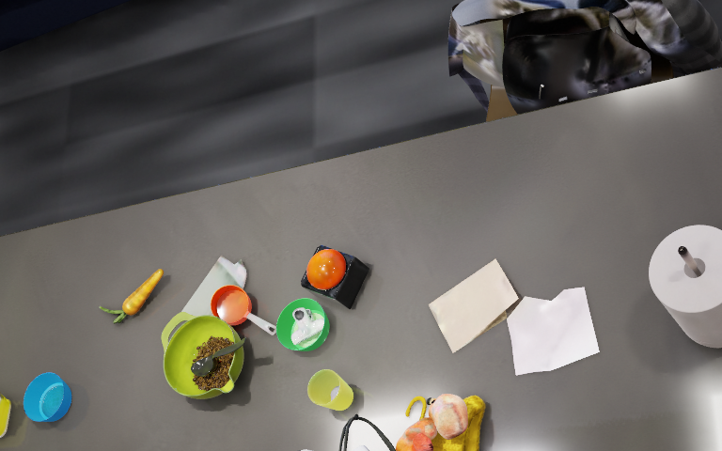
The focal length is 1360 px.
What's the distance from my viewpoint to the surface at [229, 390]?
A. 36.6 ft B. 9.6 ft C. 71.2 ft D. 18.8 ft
B. 9.6 ft

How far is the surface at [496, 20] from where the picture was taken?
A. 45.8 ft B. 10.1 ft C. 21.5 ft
B. 10.1 ft

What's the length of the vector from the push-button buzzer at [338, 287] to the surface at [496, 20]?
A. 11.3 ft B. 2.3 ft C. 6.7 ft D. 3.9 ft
B. 2.3 ft

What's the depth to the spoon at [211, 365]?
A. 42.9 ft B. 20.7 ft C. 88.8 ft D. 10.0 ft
D. 10.0 ft

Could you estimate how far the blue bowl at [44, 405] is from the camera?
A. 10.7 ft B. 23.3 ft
A. 10.7 ft

